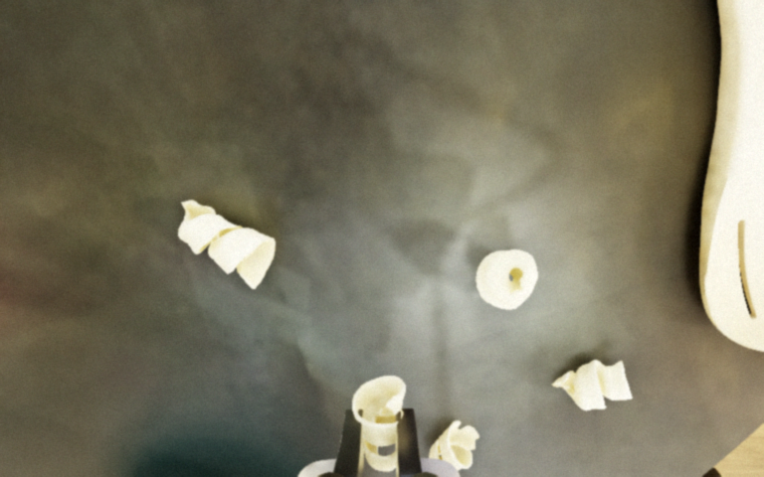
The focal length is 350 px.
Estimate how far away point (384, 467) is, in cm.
13.5
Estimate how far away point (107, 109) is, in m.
0.132
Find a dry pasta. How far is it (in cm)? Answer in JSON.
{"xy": [253, 255], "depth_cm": 15.1}
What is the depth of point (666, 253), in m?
0.144
